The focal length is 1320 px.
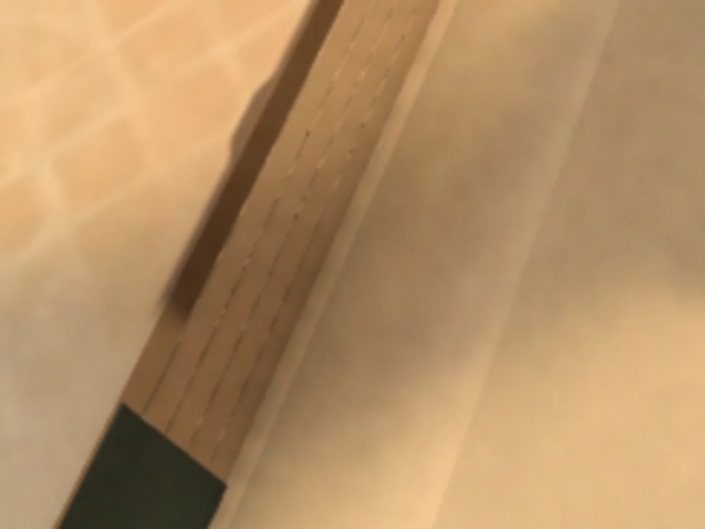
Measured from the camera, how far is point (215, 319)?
31.9 centimetres

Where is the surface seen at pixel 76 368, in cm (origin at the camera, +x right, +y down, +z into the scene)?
(-5.8, 2.2, 30.5)

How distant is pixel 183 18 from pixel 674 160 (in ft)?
0.439

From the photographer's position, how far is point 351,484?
0.313 metres

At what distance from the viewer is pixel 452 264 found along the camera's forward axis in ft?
1.096

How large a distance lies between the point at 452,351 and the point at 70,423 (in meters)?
0.086

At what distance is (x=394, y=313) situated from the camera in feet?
1.096

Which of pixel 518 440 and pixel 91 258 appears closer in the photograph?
pixel 518 440

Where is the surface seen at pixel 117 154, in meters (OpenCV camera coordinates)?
(-0.056, -0.027, 0.338)

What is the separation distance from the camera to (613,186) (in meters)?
0.323

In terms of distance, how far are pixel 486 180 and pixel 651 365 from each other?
0.077m

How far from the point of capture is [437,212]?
346 mm

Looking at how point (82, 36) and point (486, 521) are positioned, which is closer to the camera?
point (486, 521)

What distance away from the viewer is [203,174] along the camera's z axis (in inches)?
12.67

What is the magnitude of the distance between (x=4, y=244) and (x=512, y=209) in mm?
122

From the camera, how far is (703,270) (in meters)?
0.297
